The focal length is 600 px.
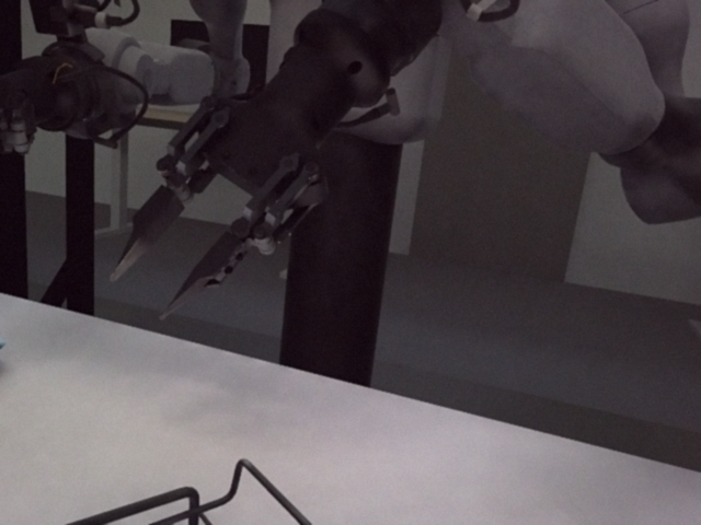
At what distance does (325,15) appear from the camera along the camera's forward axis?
1.161ft

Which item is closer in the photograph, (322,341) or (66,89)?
(66,89)

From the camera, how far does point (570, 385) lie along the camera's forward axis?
2061mm

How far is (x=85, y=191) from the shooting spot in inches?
60.66

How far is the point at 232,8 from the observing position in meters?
0.858

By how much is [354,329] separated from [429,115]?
0.275 m

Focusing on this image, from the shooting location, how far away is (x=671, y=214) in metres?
0.599

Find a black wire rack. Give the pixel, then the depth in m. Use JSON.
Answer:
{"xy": [105, 517], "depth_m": 0.228}

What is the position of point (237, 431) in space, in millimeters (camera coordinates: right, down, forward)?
(-72, 108, 378)

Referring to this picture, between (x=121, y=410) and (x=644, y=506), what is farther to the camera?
(x=121, y=410)

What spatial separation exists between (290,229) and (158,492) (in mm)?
164

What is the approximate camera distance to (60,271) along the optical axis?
5.086 ft

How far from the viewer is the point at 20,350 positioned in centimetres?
45.0

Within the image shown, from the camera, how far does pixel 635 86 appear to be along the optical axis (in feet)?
1.591

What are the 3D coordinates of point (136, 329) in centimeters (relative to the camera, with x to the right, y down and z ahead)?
(-18.7, 5.9, 51.5)

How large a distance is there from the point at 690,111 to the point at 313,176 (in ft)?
1.247

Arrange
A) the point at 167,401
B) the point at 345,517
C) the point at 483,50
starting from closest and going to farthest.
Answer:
the point at 345,517 → the point at 167,401 → the point at 483,50

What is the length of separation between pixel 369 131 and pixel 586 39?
0.274 metres
